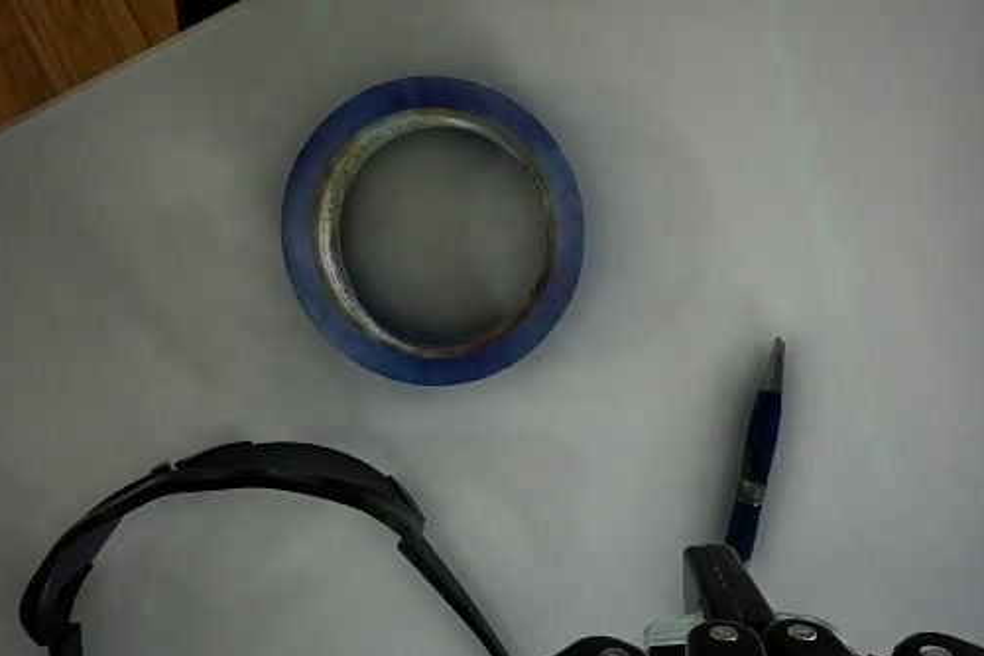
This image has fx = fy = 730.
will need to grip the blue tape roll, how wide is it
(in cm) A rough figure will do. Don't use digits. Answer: ten centimetres
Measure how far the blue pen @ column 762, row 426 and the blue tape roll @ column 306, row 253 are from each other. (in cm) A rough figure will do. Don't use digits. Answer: sixteen centimetres
